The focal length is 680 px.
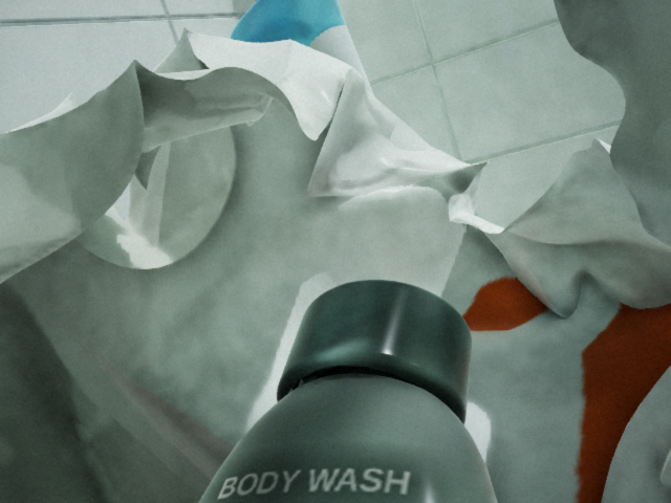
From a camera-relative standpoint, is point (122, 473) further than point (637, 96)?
Yes

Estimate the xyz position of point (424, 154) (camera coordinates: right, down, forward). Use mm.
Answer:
(31, -34, 236)

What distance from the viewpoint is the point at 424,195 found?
22.5cm

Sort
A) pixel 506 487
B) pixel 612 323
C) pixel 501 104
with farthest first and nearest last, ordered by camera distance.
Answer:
pixel 501 104, pixel 612 323, pixel 506 487

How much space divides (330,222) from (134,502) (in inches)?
5.60

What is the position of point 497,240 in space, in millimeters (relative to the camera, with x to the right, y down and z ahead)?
(51, -3, 215)

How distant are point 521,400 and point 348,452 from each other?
0.069m

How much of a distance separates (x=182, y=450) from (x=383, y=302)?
0.114 metres

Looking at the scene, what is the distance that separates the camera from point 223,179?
20.5 centimetres

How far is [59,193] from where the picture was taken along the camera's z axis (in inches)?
5.35

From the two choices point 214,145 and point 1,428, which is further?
point 1,428

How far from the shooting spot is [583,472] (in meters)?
0.140

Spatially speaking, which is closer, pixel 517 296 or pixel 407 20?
pixel 517 296

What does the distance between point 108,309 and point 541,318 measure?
0.138 metres

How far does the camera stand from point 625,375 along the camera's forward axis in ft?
0.533

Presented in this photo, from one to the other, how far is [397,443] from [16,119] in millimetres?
275

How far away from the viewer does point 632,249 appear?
0.567 feet

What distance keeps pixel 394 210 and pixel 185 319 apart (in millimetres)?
75

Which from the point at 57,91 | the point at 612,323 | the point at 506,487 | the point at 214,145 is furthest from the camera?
the point at 57,91

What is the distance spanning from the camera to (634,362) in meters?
0.165

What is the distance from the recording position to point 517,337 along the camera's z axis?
0.643ft

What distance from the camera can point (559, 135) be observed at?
45.6cm

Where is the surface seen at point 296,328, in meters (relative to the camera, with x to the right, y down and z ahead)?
(-0.013, 0.025, 0.218)
